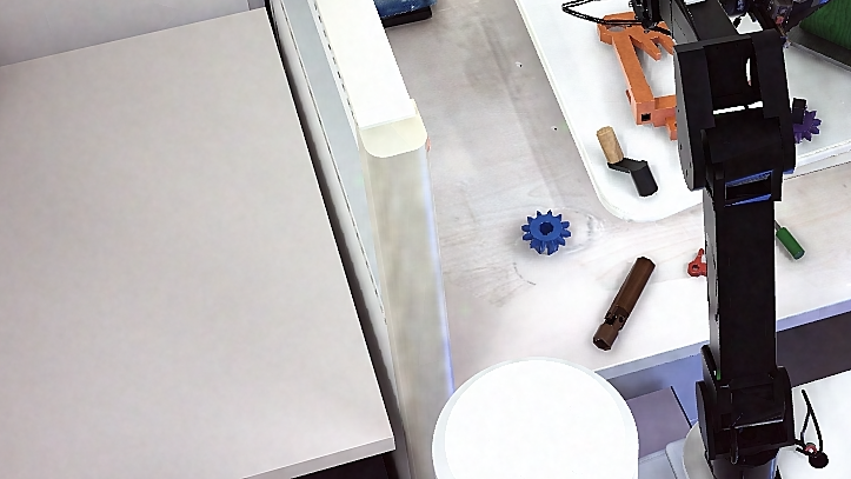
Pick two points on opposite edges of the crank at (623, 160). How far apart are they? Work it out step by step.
True span ≈ 8.5 cm
Endpoints: (596, 134), (655, 191)
Span in the image = √((655 − 596)² + (191 − 134)²) = 82 px
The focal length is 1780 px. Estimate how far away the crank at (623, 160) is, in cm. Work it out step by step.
Depth = focal length × true span ÷ span in the image = 1780 × 8.5 ÷ 82 = 184.5 cm
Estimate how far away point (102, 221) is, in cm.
187.3
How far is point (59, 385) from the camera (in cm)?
174.3
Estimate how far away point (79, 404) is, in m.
1.729
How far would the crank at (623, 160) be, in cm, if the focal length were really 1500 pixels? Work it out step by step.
Depth = focal length × true span ÷ span in the image = 1500 × 8.5 ÷ 82 = 155.5 cm
